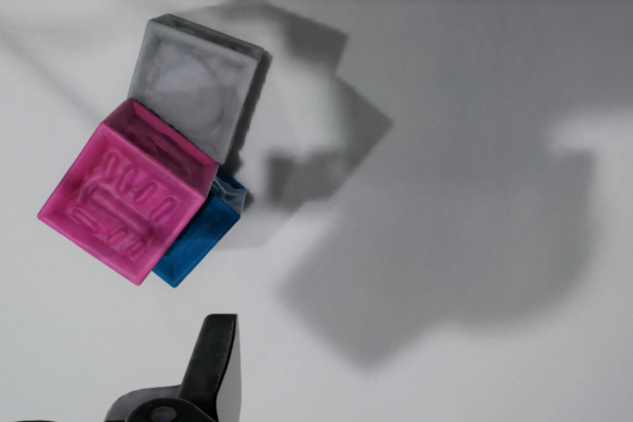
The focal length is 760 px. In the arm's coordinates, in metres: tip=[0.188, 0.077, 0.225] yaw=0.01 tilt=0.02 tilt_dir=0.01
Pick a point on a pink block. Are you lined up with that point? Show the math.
Pink block: at (138, 212)
Where the gripper would land: (354, 112)
Offset right in the image ≈ -0.101 m
Offset up in the image ≈ -0.023 m
Image right, in the arm's axes = (cos(yaw), sin(yaw)) = (cos(0.01), sin(0.01)) = (1.000, 0.010)
Image up, in the arm's axes = (-sin(yaw), cos(yaw)) = (-0.010, 1.000)
Move = offset right × image right + offset up × image up = -0.101 × (1.000, 0.010) + (-0.023) × (-0.010, 1.000) = (-0.101, -0.024) m
Target = tip + move = (0.188, 0.077) + (-0.101, -0.024) = (0.087, 0.053) m
Distance to move = √((-0.101)² + (-0.024)²) = 0.104 m
Lined up (within 0.02 m)? 0.104 ≥ 0.02, so no
